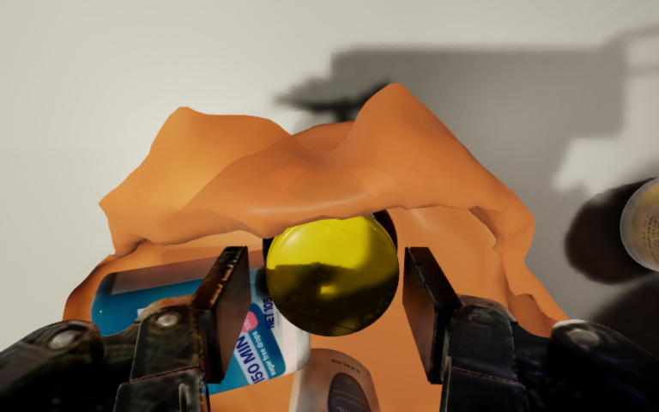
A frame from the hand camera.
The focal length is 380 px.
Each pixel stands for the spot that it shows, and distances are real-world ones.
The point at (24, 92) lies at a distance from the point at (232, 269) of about 19 centimetres.
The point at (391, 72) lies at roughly 21 centimetres from the camera.
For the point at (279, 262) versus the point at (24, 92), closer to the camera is the point at (279, 262).
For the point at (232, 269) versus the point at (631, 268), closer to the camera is the point at (232, 269).
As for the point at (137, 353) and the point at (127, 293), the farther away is the point at (127, 293).
